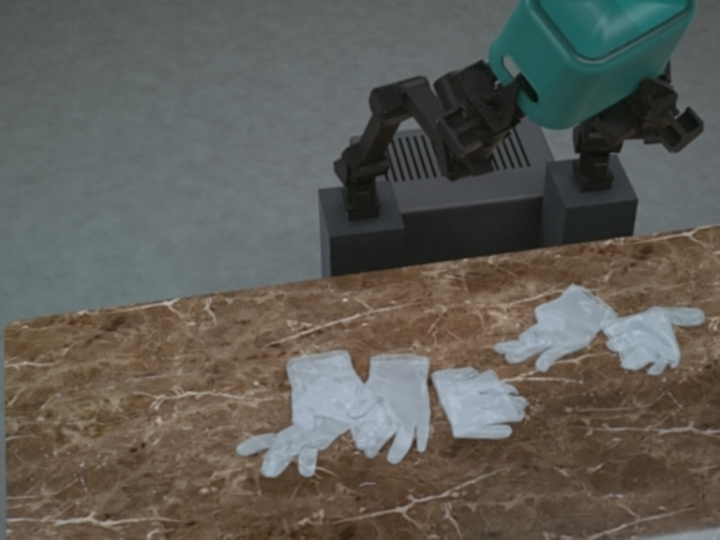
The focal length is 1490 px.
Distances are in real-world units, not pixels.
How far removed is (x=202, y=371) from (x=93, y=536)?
1.193ft

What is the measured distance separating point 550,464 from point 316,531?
38.2cm

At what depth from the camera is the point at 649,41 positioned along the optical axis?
1.924m

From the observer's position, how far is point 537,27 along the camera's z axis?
1.908m

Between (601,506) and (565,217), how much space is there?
700mm

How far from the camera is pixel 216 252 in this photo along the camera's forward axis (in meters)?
3.791

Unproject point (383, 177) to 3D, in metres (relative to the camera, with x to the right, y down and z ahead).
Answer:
(0.048, -0.185, 2.976)

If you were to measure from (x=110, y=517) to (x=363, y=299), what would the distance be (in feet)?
1.986

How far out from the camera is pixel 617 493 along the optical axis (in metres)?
2.265

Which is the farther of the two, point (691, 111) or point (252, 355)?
point (252, 355)

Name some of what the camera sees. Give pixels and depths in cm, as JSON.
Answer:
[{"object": "white folded glove", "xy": [645, 339], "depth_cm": 248.9}, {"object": "white overlapping glove", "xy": [315, 395], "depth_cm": 240.4}]

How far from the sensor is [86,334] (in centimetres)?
253.3

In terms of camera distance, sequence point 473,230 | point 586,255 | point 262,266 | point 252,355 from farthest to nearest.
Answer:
point 262,266
point 473,230
point 586,255
point 252,355

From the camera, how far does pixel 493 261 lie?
2.656 meters

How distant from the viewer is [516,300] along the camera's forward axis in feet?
8.465

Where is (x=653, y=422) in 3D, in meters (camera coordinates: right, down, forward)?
(0.468, 0.243, 2.370)

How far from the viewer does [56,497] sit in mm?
2274

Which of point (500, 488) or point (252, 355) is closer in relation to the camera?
point (500, 488)
